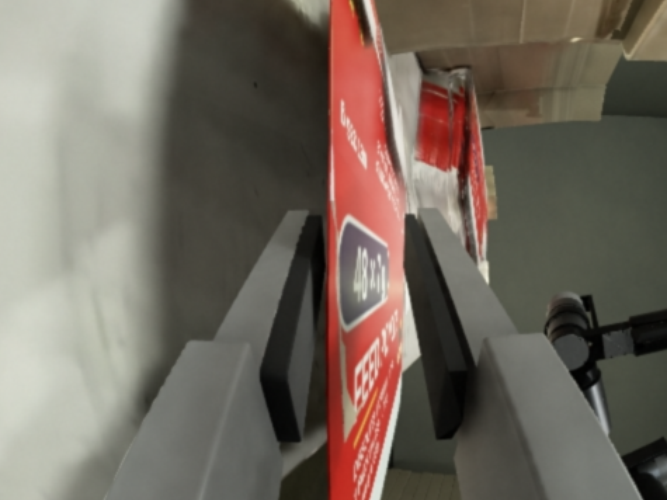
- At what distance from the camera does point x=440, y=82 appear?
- About 532 mm.
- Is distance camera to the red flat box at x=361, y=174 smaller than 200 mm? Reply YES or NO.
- YES.
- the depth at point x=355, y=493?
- About 80 mm.
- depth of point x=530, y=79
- About 571 mm.
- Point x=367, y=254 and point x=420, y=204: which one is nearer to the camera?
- Point x=367, y=254.
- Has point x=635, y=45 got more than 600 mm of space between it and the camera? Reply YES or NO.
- NO.
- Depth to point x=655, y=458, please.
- About 452 mm.
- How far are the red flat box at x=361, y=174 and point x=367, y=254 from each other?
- About 21 mm.
